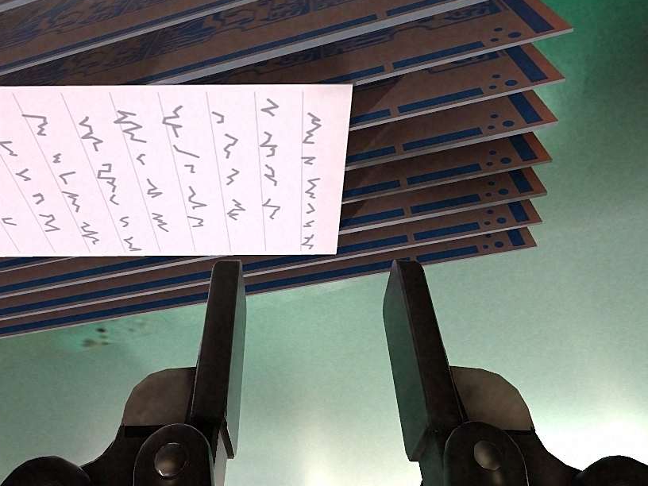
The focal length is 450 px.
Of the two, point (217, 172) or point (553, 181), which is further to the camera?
point (553, 181)

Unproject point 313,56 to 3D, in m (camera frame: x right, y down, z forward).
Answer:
(-0.003, -0.058, 0.137)

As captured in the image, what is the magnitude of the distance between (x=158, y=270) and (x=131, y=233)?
37 millimetres

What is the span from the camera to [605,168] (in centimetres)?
171.1

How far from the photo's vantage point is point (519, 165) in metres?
0.145

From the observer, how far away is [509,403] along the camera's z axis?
86 mm

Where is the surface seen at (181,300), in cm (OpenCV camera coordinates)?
(-6.2, 2.5, 19.5)

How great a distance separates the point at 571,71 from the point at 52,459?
1658mm

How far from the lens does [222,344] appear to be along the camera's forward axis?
0.087 meters

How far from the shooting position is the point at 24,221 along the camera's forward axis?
0.149m

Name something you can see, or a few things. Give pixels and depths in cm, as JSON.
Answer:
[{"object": "paper sheet", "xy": [86, 173], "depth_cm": 13.6}]

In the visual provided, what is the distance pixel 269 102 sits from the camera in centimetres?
12.2

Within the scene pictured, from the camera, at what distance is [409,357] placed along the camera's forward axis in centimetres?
9.3

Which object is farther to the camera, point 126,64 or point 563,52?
point 563,52

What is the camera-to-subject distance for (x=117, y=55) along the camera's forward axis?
0.458 feet

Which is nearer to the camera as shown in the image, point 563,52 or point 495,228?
point 495,228

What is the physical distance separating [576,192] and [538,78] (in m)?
1.898
